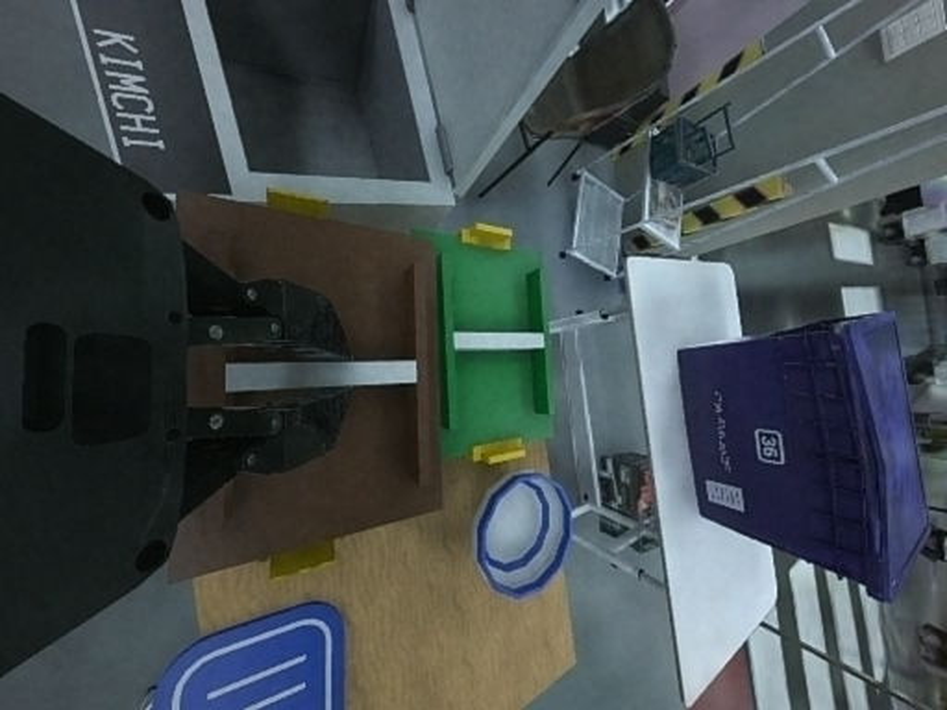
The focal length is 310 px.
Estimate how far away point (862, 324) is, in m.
0.613
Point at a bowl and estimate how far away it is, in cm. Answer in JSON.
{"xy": [518, 526], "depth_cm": 35.0}
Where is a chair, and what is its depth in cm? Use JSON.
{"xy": [559, 113], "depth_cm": 124.1}
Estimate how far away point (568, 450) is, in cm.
164.8
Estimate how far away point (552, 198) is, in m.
1.722
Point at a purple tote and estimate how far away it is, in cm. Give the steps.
Position in the image: (781, 455)
Opposite edges: (783, 331), (823, 569)
Span in the image = √((823 - 783)² + (569 - 331)²) = 241 px
True span ≈ 50.8 cm
Distance from the camera = focal length × true span / span in the image = 310 × 50.8 / 241 = 65.3 cm
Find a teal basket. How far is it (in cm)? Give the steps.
Position in the image: (683, 169)
Opposite edges: (683, 116), (703, 181)
Span in the image = √((703 - 683)² + (181 - 116)²) = 68 px
True span ≈ 29.8 cm
Distance from the camera = focal length × true span / span in the image = 310 × 29.8 / 68 = 135.9 cm
